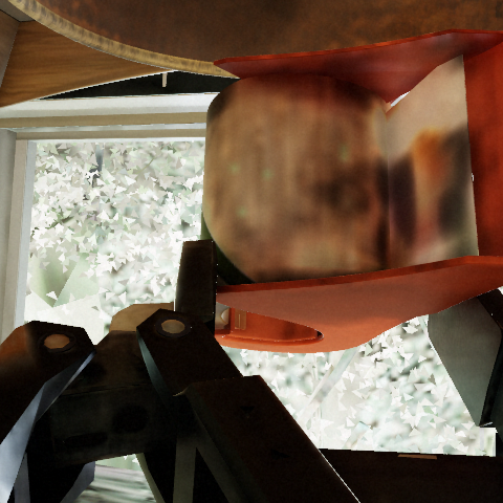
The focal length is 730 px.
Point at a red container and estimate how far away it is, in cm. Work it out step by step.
Location: (329, 254)
Endpoints: (348, 47), (390, 328)
Span in the image = √((390 - 348)² + (328 - 47)²) = 284 px
Real span ≈ 6.3 cm
Depth = focal length × real span / span in the image = 730 × 6.3 / 284 = 16.2 cm
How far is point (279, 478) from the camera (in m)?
0.08
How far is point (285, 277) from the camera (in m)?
0.16
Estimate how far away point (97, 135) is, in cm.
77.3
